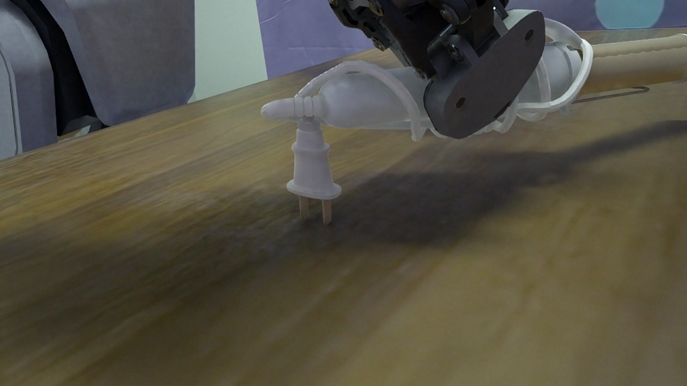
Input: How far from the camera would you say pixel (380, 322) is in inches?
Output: roughly 7.1 in
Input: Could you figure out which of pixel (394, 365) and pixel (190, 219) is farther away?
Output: pixel (190, 219)
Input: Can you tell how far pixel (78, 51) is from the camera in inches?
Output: roughly 21.1 in
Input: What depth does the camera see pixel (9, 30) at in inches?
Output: roughly 20.5 in
